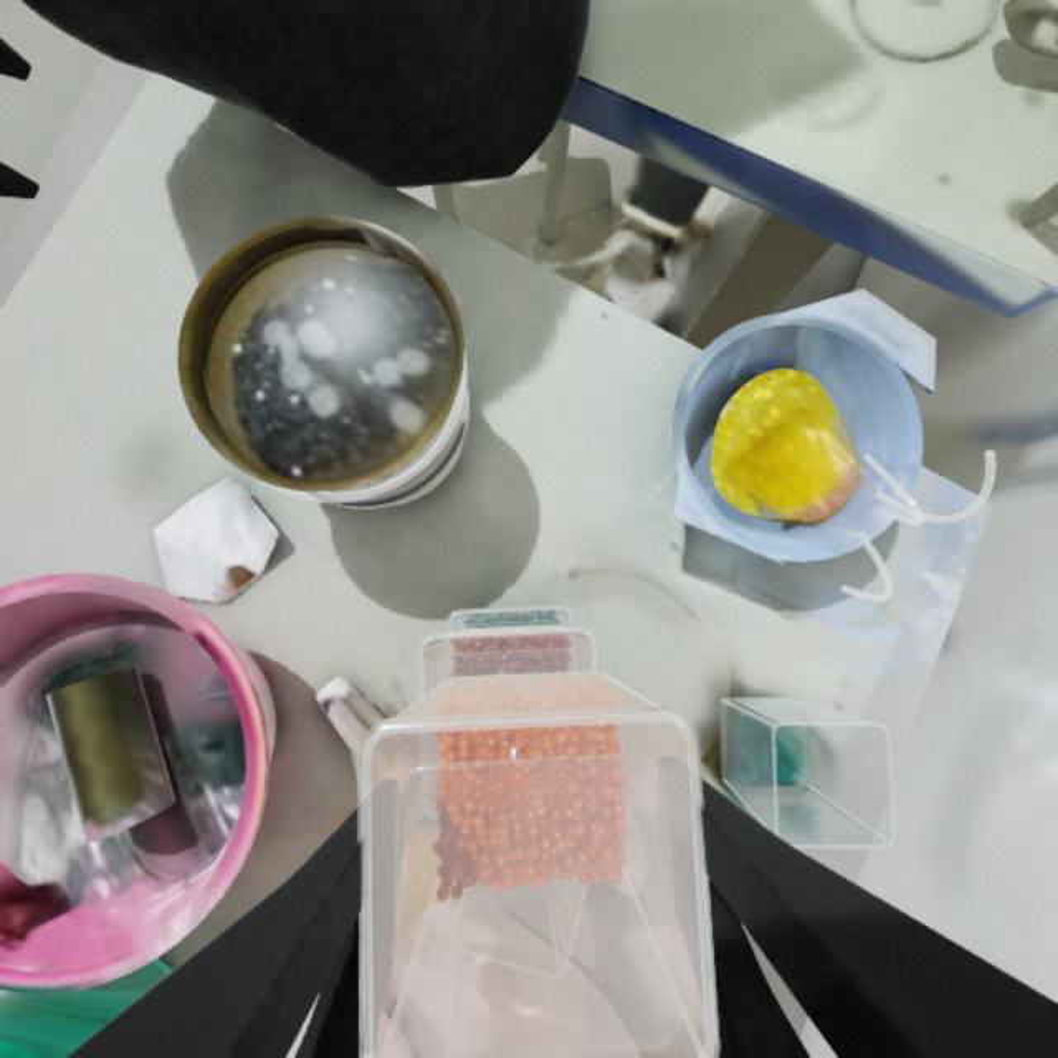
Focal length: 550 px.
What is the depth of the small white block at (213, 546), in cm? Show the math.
Physical size ≈ 6.5 cm
Opposite edges: (165, 585), (260, 509)
Size in the image = sqrt((260 - 165)^2 + (585 - 509)^2) = 122 px
Depth = focal length * physical size / size in the image = 550 * 6.5 / 122 = 29.3 cm
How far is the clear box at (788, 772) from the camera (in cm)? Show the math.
Physical size ≈ 7.7 cm
Opposite edges: (720, 772), (892, 772)
Size in the image = 892 - 720 = 172 px
Depth = focal length * physical size / size in the image = 550 * 7.7 / 172 = 24.6 cm
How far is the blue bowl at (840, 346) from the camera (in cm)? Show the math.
Physical size ≈ 12.8 cm
Opposite edges: (769, 558), (827, 299)
Size in the image = sqrt((827 - 769)^2 + (558 - 299)^2) = 265 px
Depth = focal length * physical size / size in the image = 550 * 12.8 / 265 = 26.6 cm
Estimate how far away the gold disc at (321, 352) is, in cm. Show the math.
Physical size ≈ 10.7 cm
Opposite edges: (178, 375), (462, 331)
Size in the image = sqrt((462 - 178)^2 + (375 - 331)^2) = 287 px
Depth = focal length * physical size / size in the image = 550 * 10.7 / 287 = 20.5 cm
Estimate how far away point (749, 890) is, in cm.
6.8
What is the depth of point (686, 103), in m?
0.313
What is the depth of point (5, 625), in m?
0.229
